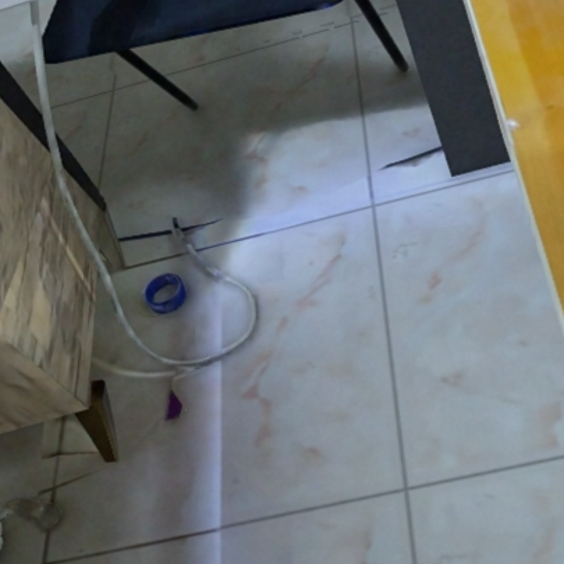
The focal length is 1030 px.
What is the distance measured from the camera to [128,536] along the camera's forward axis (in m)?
1.101

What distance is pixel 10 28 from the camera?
1.856 metres

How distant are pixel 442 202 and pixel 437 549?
1.444 feet

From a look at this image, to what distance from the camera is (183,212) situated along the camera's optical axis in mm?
1389

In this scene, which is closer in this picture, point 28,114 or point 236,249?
point 28,114

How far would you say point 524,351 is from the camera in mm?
1072

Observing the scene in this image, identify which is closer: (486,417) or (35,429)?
(486,417)

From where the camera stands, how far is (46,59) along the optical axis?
1.139 metres

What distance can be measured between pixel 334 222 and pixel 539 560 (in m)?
0.505

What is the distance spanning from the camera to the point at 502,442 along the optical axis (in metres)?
1.018

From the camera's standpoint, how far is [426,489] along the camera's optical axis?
1015 millimetres

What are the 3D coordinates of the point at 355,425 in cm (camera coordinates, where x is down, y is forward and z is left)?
(15.0, 108.8, -7.8)

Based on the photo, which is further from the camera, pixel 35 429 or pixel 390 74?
pixel 390 74

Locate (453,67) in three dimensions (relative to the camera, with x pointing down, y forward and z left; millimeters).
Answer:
(-241, 1129, -192)

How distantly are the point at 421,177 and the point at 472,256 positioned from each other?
0.154 meters

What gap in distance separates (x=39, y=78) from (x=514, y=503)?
63.0cm

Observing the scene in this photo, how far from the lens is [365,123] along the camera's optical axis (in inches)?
54.27
